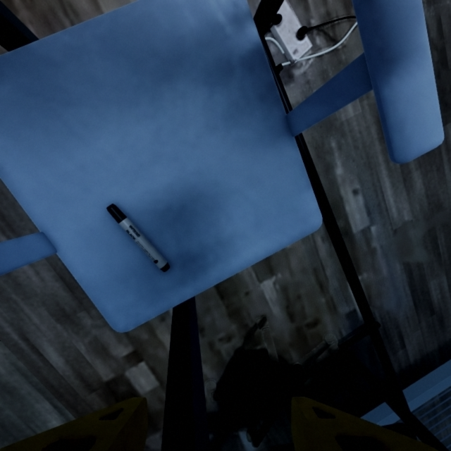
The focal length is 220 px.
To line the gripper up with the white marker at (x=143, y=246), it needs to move 0.13 m to the left.
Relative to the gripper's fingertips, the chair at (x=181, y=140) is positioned 0.07 m to the left, 0.17 m up and 0.30 m forward.
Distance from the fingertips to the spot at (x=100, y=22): 0.45 m.
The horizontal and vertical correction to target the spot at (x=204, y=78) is 0.03 m to the left and 0.26 m up.
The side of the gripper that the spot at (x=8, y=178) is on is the left.
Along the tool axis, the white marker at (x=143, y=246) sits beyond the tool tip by 0.29 m.
